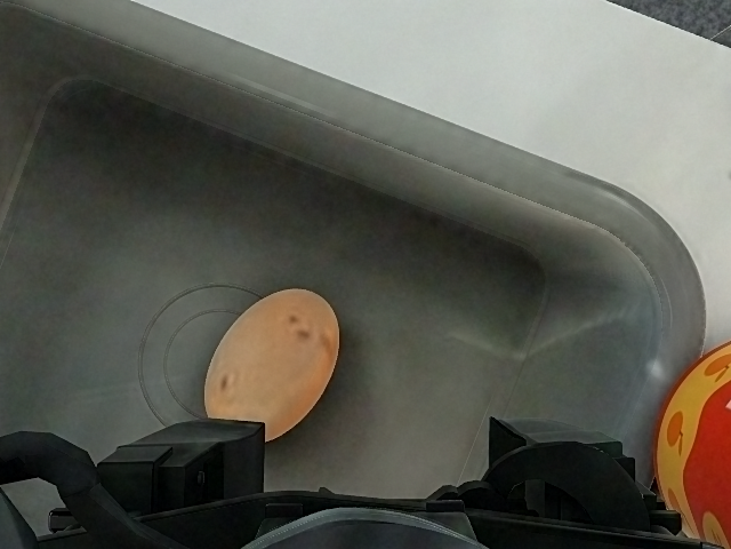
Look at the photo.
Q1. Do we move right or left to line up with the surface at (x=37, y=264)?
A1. left

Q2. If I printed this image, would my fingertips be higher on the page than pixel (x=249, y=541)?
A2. Yep.

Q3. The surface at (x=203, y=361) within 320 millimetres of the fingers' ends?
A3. Yep.

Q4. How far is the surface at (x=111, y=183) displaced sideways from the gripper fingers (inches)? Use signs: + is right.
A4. -3.5

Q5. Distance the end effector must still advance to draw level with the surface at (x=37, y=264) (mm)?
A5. 120

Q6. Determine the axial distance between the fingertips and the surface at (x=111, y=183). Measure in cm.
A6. 11.9

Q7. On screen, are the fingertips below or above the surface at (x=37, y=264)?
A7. Below.

